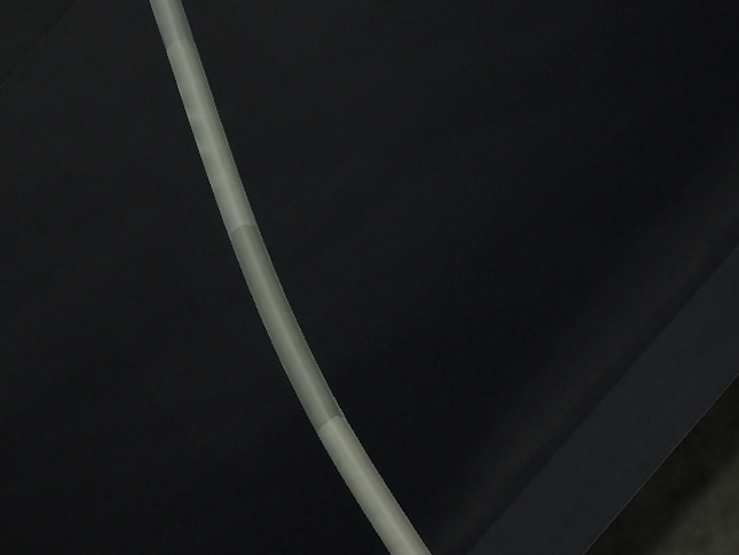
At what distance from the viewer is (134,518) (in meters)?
1.198

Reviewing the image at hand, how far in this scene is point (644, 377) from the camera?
1.231 m

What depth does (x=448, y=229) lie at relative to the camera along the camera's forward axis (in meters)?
1.240

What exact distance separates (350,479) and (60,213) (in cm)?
72.7

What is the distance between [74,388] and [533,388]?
144 mm

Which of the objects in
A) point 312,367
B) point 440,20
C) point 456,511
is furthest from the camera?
point 440,20

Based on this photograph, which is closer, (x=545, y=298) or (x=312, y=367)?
(x=312, y=367)

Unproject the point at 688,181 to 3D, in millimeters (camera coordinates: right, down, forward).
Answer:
(101, -30, 1241)

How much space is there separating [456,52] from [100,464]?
0.183m

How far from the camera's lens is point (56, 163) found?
4.150 ft

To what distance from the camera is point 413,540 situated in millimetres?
529

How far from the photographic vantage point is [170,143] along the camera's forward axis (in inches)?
49.80

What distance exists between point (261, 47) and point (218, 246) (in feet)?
0.249

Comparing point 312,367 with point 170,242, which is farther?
point 170,242

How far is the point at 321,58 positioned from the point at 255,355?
4.38 inches

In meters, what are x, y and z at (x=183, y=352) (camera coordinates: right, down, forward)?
(-0.058, 0.023, 1.226)

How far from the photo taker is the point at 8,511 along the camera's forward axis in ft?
3.948

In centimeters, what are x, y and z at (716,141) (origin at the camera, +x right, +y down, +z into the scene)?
(11.1, -4.3, 124.7)

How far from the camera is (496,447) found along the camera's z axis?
119.9 centimetres

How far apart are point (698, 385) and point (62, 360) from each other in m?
0.210

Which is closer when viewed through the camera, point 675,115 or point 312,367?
point 312,367

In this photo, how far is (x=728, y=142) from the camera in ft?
4.089

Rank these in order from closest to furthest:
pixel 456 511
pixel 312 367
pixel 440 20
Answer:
pixel 312 367, pixel 456 511, pixel 440 20
